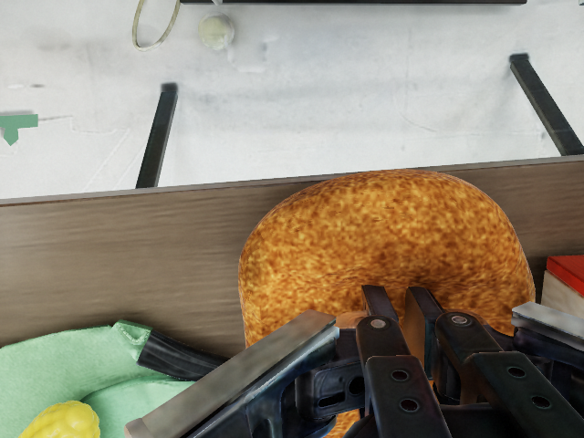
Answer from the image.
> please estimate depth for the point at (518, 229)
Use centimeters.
Roughly 20.6 centimeters.
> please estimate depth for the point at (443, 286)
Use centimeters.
Roughly 14.6 centimeters.
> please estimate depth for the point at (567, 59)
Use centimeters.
Roughly 83.0 centimeters.
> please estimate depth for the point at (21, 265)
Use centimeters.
Roughly 21.8 centimeters.
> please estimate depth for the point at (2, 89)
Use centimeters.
Roughly 88.3 centimeters.
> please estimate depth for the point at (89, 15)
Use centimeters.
Roughly 83.9 centimeters.
